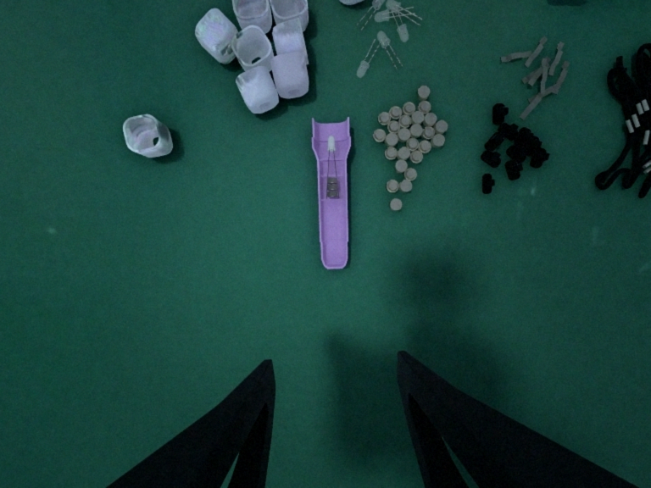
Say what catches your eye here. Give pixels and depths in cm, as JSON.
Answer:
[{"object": "white cap", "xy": [286, 84], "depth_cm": 15.7}, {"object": "purple shell", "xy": [331, 187], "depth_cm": 16.8}]

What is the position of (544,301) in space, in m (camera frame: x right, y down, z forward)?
(0.139, 0.036, 0.182)

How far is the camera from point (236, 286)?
0.180 m

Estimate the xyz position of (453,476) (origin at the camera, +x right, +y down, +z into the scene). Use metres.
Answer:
(0.037, 0.066, 0.081)

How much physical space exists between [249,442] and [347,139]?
0.153 meters

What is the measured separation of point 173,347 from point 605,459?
0.289m

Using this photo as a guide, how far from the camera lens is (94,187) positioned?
177 millimetres

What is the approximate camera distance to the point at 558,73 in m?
0.177

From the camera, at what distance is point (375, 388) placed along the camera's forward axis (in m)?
0.183

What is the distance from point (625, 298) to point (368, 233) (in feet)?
0.556

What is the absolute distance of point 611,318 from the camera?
18.3cm

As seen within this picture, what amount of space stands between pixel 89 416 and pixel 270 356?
122 millimetres

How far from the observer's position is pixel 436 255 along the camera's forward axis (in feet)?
0.592

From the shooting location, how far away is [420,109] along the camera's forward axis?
17.4cm

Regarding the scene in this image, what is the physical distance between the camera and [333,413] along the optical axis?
184 millimetres
